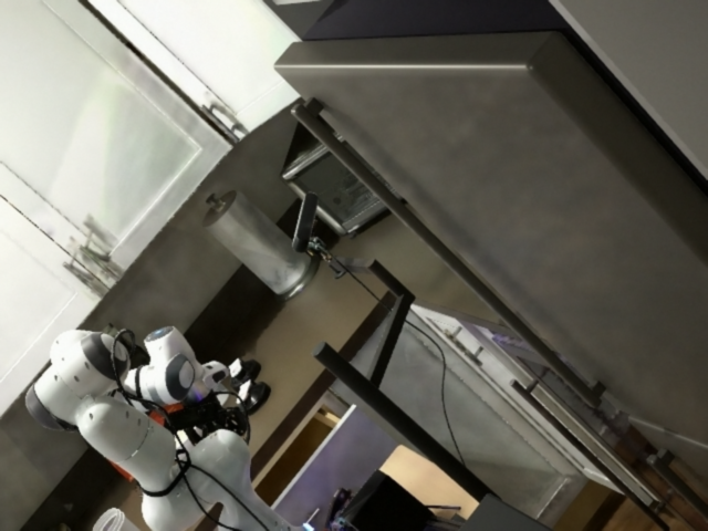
Roughly how far is the paper towel roll @ [261, 256] from the paper towel holder @ [315, 266] in the actual scene?
1. 0.3 feet 2. 2.2 feet 3. 1.1 feet 4. 0.5 feet
4
Taking depth into account, what's the distance between the point at [647, 199] and the point at [111, 166]?
1. 1.5 feet 2. 3.2 feet 3. 6.8 feet
3
What is the distance between the camera and the paper towel roll @ [261, 256]?
1. 12.9 feet 2. 24.6 feet
1
How far is the point at [195, 227] to the point at [257, 142]?
1. 1.8 feet 2. 1.0 feet
2
Give me the direct distance from the point at [23, 121] to the point at [174, 277].
1. 10.8 feet 2. 2.3 feet 3. 3.9 feet 4. 6.5 feet
2
whether the paper towel holder @ [315, 266] is farther from the viewer than the point at [647, 199]
1. Yes 2. No
1
How far is the point at [142, 259] from me, looking through this camera?
1. 13.2 feet 2. 6.4 feet 3. 55.6 feet 4. 27.1 feet
1
